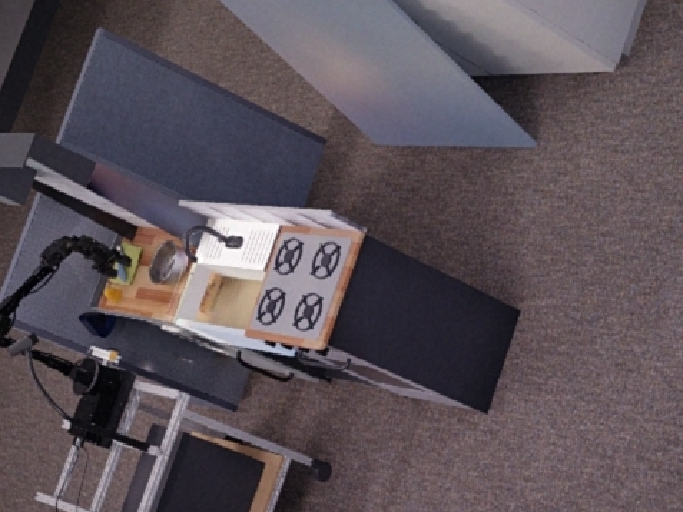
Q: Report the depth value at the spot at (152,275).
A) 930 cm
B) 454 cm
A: B) 454 cm
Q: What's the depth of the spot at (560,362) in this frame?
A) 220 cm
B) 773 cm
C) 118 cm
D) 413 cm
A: D) 413 cm
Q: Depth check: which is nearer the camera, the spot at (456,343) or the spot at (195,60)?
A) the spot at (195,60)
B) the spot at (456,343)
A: B) the spot at (456,343)
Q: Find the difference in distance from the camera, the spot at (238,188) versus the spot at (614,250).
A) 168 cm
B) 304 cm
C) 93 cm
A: C) 93 cm
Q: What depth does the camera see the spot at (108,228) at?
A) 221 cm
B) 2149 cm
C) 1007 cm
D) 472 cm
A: D) 472 cm
